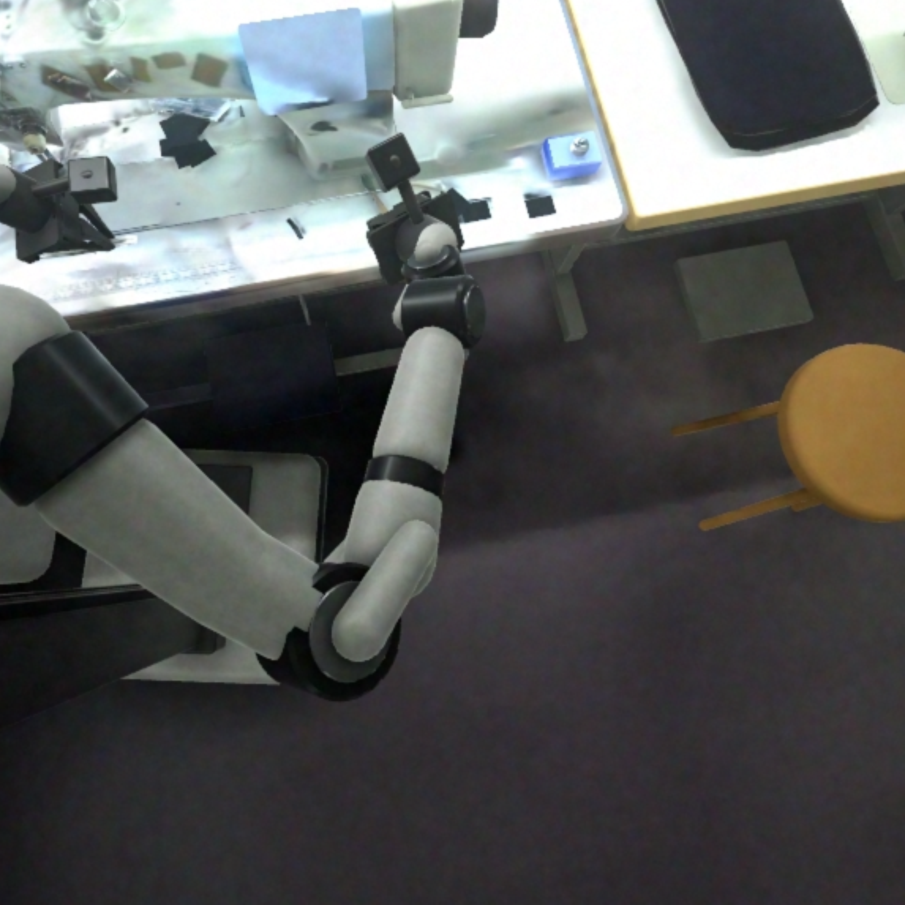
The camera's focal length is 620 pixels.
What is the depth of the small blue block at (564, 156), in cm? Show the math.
Real span: about 7.5 cm
Endpoints: (543, 160), (599, 151)
Span in pixels = sqrt((599 - 543)^2 + (160 - 151)^2) = 57 px
Depth = focal length * real span / span in pixels = 620 * 7.5 / 57 = 81.6 cm
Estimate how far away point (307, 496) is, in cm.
130.7
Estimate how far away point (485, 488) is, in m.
1.505
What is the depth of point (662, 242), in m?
1.661
